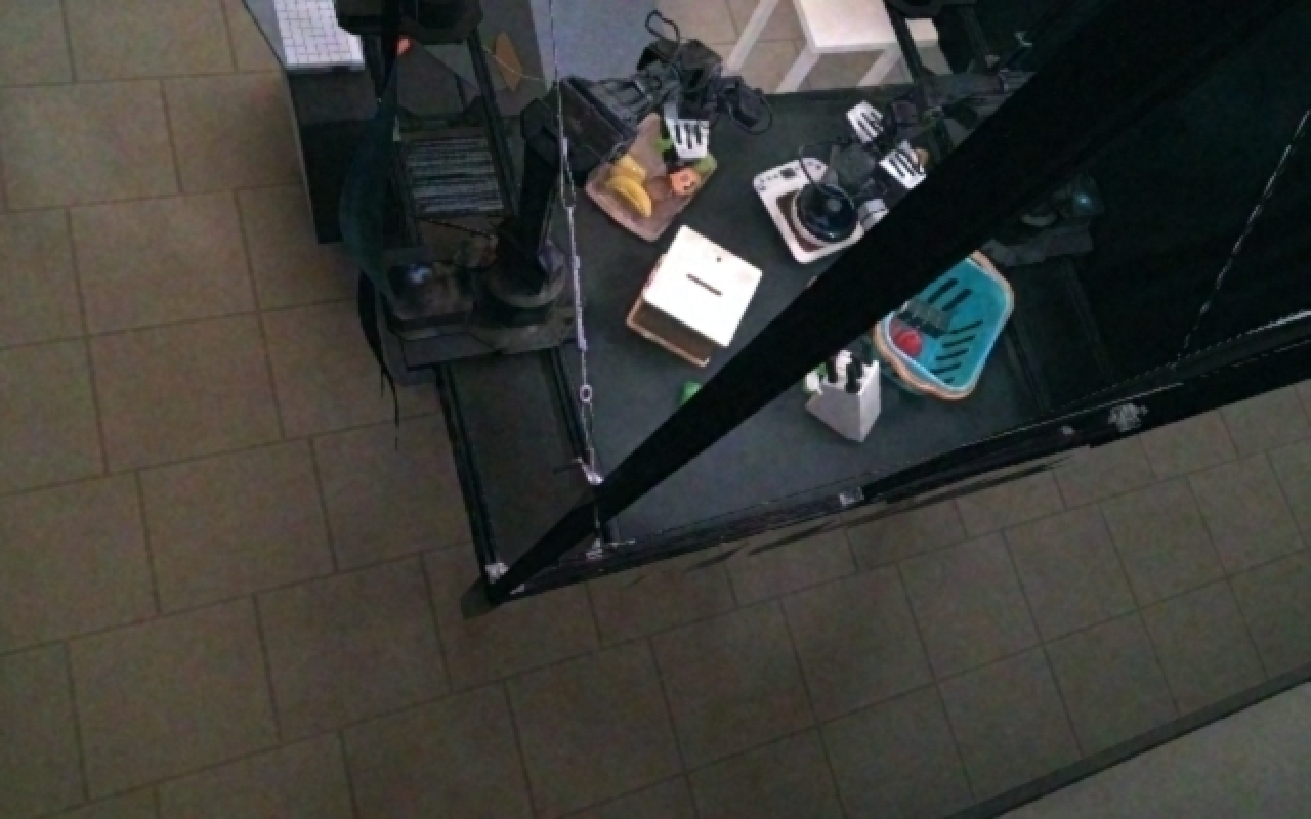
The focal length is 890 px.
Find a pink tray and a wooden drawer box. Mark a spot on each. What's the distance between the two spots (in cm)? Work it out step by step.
Pink tray: pixel (625, 213), depth ≈ 148.1 cm
Wooden drawer box: pixel (687, 330), depth ≈ 136.8 cm
Gap in the image plane ≈ 22.8 cm
Depth gap = 148.1 - 136.8 = 11.3 cm
Distance = sqrt(gap in the image plane^2 + depth gap^2) = sqrt(22.8^2 + 11.3^2) = 25.4 cm
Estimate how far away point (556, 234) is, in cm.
139.8
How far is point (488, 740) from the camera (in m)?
1.906
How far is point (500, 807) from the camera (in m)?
1.877
